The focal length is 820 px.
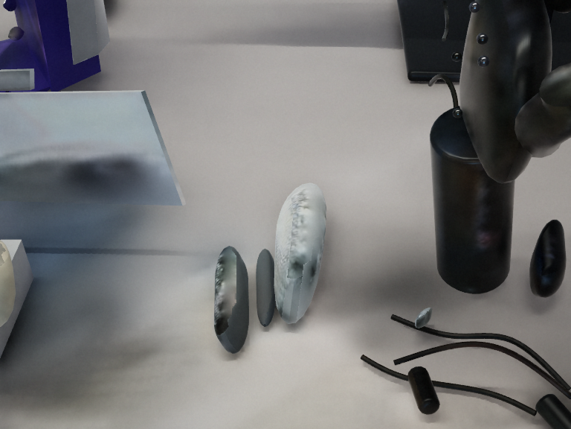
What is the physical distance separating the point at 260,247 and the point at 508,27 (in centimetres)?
23.3

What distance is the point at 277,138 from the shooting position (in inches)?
24.76

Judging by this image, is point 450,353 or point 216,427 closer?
point 216,427

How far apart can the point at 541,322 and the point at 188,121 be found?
0.309 metres

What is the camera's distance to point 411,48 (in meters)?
0.712

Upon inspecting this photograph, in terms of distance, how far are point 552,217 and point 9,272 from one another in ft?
1.168

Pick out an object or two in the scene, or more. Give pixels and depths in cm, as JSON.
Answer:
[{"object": "pale rectangular panel", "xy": [71, 151], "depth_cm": 48.3}]

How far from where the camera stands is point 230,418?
44.0 cm

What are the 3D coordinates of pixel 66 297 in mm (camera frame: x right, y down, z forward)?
(-135, 51, 504)

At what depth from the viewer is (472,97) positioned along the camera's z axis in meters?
0.398

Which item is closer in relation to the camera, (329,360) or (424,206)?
(329,360)

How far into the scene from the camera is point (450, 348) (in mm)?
436

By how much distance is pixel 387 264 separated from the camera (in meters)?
0.527

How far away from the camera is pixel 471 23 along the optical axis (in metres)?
0.409

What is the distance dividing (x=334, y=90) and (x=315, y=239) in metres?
0.228

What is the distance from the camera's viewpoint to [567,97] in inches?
12.34

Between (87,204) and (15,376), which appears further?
(87,204)

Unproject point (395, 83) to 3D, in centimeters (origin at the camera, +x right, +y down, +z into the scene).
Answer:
(9.2, -11.0, 68.9)
